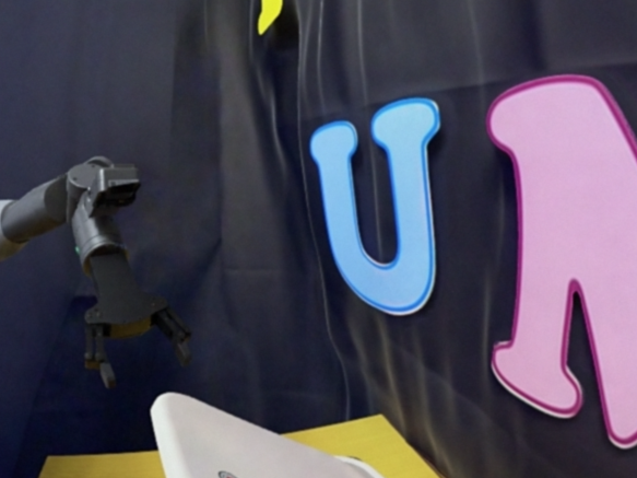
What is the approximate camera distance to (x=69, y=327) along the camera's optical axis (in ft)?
3.328

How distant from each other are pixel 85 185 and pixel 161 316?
0.196m

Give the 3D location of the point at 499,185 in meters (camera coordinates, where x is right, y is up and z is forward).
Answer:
(0.175, 0.055, 0.347)

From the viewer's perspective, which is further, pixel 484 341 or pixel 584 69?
pixel 484 341

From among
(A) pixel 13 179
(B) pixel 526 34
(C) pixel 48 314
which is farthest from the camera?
(C) pixel 48 314

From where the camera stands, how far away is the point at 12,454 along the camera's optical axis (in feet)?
3.178

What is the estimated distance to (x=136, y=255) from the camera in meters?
1.062

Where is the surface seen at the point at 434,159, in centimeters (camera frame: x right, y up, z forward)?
(13.6, 9.7, 44.2)

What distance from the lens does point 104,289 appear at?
353mm

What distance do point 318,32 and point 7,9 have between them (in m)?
1.113

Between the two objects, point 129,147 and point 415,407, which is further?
point 129,147

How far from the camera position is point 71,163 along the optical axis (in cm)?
97.8

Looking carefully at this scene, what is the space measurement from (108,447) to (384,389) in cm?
99.7

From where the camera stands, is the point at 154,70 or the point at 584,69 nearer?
the point at 584,69

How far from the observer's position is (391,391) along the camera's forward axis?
75.5 centimetres

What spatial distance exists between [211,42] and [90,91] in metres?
0.387

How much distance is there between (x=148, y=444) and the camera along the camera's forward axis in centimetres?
112.7

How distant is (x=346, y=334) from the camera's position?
0.936 meters

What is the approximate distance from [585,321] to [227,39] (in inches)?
42.18

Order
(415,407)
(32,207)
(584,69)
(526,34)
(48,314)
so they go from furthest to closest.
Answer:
(48,314)
(415,407)
(32,207)
(526,34)
(584,69)

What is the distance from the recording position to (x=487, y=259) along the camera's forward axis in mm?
383

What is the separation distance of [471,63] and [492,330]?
0.927 feet

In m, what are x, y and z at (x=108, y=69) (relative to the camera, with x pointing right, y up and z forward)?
(-0.620, 0.510, 0.966)
